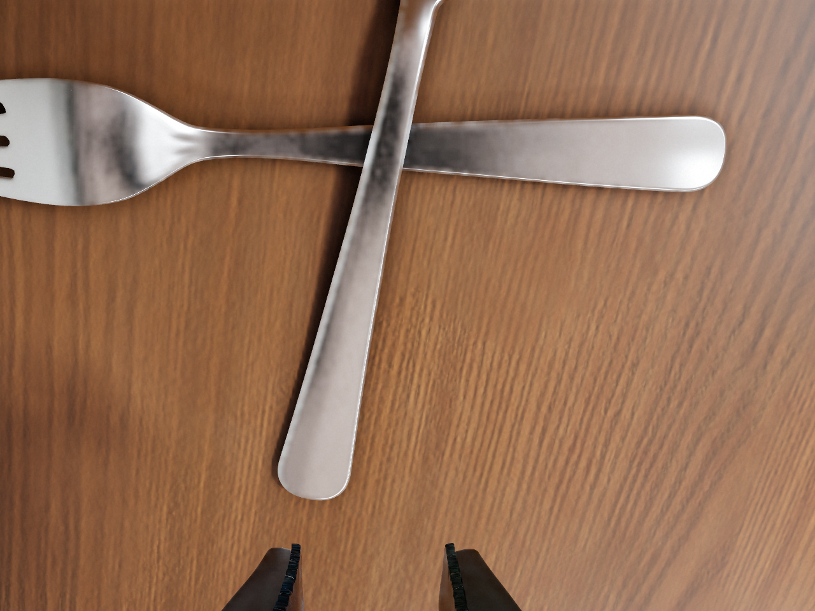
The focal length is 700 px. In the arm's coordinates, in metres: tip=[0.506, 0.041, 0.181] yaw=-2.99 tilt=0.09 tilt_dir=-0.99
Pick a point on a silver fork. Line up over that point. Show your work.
Silver fork: pixel (74, 135)
Where the gripper would land: (389, 350)
Error right in the image: about -0.064 m
Error up in the image: about 0.055 m
Image right, in the arm's axes = (cos(yaw), sin(yaw)) = (cos(-2.99), sin(-2.99)) = (-0.989, -0.151)
Image up, in the arm's axes = (-sin(yaw), cos(yaw)) = (0.151, -0.989)
Move = error right * image right + error up * image up = -0.064 * (-0.989, -0.151) + 0.055 * (0.151, -0.989) = (0.072, -0.045) m
New position = tip + move = (0.506, 0.041) + (0.072, -0.045) = (0.578, -0.004) m
Distance to move = sqrt(0.072^2 + (-0.045)^2) = 0.085 m
Lined up before the move (within 0.02 m)? 0.085 >= 0.02, so no
